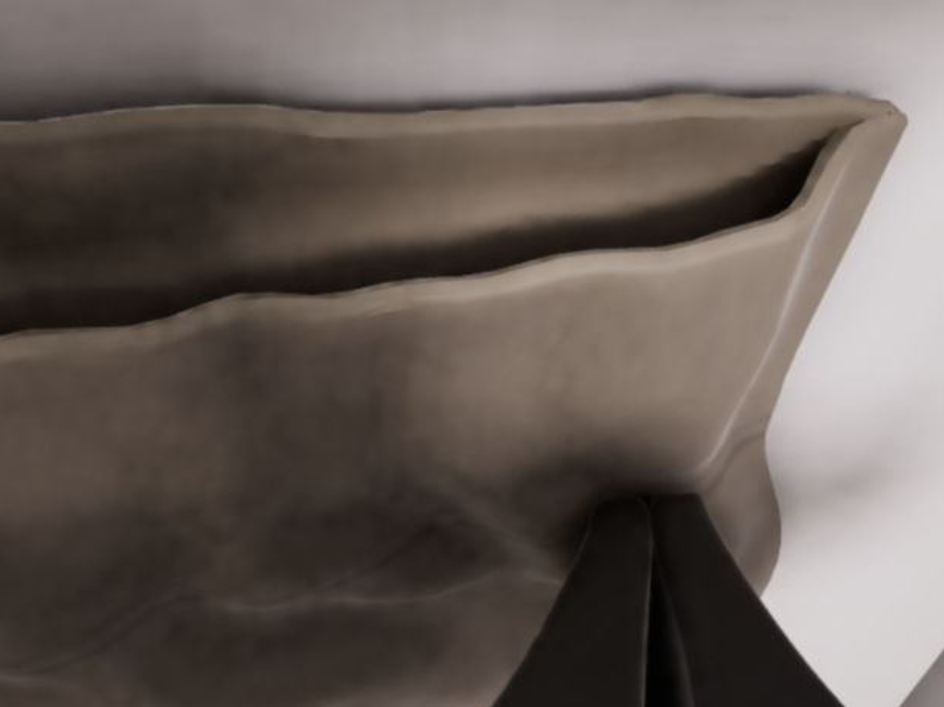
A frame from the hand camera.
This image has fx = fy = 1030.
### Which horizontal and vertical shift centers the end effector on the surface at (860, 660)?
Right 4.6 cm and down 6.9 cm.

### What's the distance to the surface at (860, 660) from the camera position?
About 19.8 cm.

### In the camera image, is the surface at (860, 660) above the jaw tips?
No.

